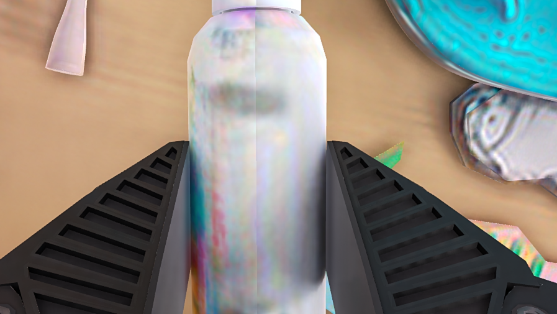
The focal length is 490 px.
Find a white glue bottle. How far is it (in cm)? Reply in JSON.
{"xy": [249, 210], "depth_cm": 9.7}
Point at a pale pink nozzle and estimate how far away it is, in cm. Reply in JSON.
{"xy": [66, 41], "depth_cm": 17.3}
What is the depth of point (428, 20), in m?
0.16
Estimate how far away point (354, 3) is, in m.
0.18
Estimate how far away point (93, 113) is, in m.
0.19
